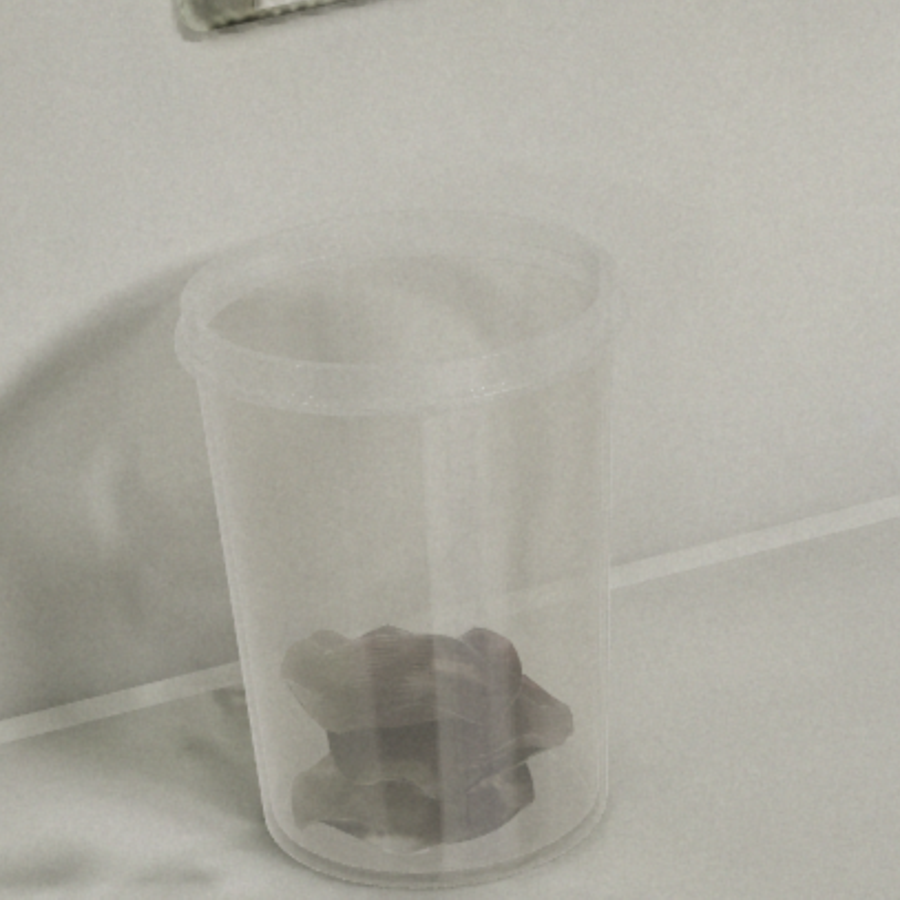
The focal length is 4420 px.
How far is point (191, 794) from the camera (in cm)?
103.7
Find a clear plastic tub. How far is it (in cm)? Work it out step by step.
Location: (352, 372)
Edge pixels: (402, 210), (402, 886)
Size in the image = 886 - 210 = 676 px
True size ~ 15.5 cm
Depth = focal length * true size / size in the image = 4420 * 15.5 / 676 = 101.3 cm
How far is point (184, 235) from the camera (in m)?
1.049
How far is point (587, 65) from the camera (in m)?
1.079
